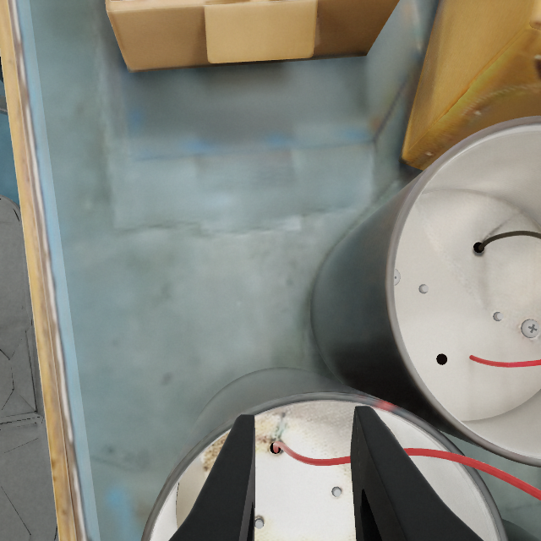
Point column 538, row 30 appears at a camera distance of 19 cm.
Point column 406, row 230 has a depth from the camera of 25 cm.
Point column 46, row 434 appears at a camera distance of 84 cm.
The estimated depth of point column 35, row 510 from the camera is 83 cm.
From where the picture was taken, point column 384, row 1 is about 28 cm away.
